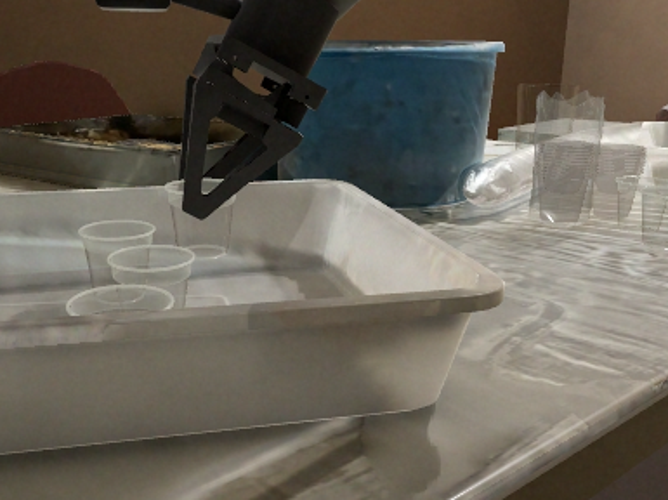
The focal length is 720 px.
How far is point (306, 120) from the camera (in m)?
0.728
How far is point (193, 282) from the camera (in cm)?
48.6
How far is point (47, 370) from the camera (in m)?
0.265
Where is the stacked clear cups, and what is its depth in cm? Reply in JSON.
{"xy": [573, 153], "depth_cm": 61.8}
